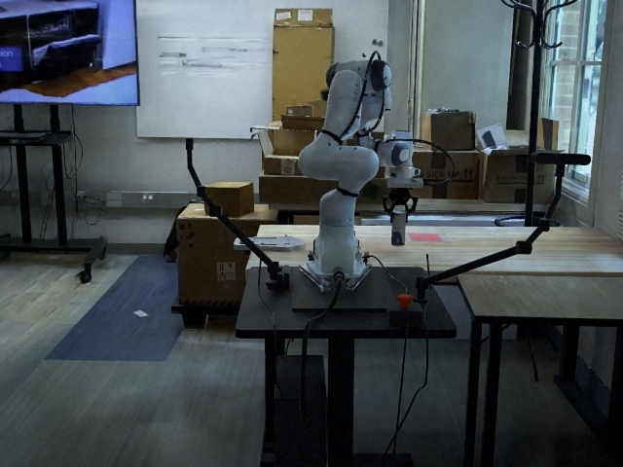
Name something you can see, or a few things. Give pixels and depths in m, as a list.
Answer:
- can [396,225]: 2.955 m
- coat stand [537,51]: 3.544 m
- flat red rectangle [436,238]: 3.234 m
- open carton [285,152]: 4.360 m

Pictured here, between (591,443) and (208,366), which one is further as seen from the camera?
(208,366)

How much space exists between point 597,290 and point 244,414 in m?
1.52

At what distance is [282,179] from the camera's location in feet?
13.11

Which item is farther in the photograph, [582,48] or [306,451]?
[582,48]

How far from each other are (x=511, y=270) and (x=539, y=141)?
1741 millimetres

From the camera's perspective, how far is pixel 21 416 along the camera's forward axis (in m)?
3.22

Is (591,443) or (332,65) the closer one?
(332,65)

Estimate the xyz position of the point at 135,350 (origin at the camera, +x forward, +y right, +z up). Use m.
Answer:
(3.948, -0.898, -0.599)

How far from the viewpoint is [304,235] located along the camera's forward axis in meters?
3.27

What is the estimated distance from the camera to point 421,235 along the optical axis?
3.28 metres

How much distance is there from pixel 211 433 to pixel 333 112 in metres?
1.44

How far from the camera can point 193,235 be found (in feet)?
13.64

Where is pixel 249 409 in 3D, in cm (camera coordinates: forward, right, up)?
(330.9, -26.5, -75.2)

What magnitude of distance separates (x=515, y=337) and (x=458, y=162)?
38.66 inches

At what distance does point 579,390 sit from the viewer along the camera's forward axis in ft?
11.29

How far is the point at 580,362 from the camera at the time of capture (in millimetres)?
3645

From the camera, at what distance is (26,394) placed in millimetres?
3428
